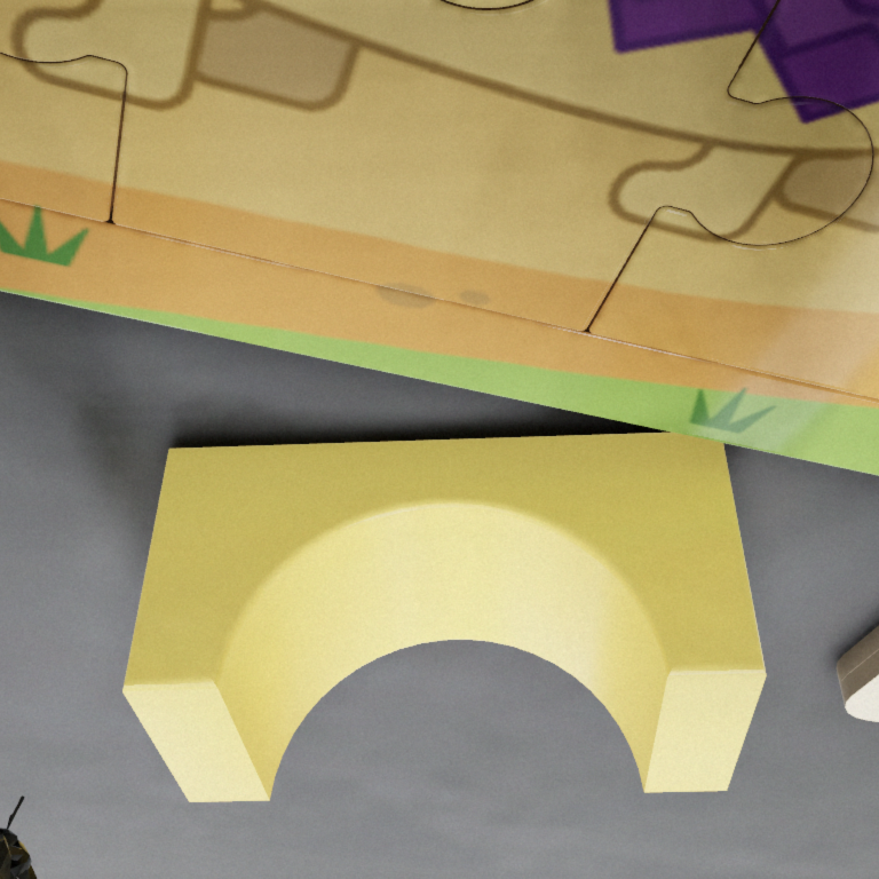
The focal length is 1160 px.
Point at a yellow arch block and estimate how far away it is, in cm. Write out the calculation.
Position in the image: (654, 546)
Opposite edges: (135, 623), (754, 610)
Span in the image = sqrt((754 - 135)^2 + (623 - 610)^2) = 619 px
Physical span: about 5.7 cm
Distance = focal length * physical span / span in the image = 1160 * 5.7 / 619 = 10.7 cm
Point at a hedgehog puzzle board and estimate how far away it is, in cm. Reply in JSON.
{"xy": [440, 332], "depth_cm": 10.2}
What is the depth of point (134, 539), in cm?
13.7
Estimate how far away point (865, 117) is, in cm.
8.4
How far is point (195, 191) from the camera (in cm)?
9.0
